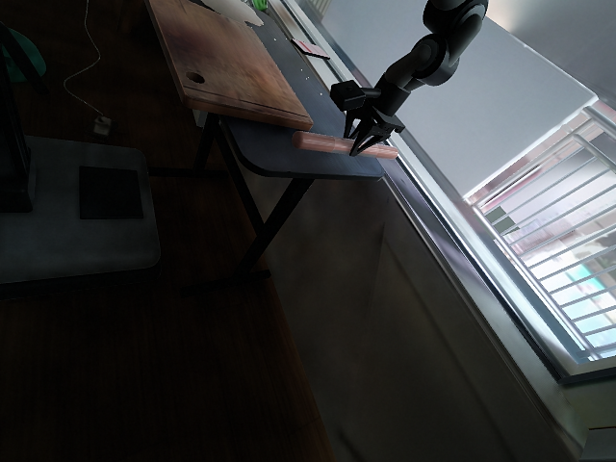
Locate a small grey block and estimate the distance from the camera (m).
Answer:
[96,132], 1.126 m

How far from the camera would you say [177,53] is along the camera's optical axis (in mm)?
481

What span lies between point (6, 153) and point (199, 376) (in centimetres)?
72.6

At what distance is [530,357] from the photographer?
0.512 meters

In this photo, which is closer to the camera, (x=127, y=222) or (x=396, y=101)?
(x=396, y=101)

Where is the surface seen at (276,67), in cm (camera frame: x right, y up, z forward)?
(-7.6, 39.7, 66.5)

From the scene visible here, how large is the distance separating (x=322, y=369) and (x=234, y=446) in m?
0.328

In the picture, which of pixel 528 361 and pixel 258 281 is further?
pixel 258 281

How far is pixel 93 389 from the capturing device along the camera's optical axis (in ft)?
2.293

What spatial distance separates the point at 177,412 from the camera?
0.753 metres

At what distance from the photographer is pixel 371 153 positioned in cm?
57.2

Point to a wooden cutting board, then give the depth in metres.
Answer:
(225, 67), 0.537 metres

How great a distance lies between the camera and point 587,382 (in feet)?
1.541

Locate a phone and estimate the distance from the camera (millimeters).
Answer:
(306, 46), 944 millimeters

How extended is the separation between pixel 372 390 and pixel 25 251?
0.928 meters

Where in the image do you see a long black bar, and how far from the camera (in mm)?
(9, 38), 1091 mm

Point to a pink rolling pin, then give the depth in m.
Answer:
[303,138], 0.452 m

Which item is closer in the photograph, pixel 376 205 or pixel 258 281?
pixel 376 205

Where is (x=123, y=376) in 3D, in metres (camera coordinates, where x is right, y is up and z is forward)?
(-0.501, -0.396, 0.741)

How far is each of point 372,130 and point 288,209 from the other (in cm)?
33.9

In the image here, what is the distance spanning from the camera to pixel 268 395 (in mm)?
889

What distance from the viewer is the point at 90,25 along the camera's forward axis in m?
1.572
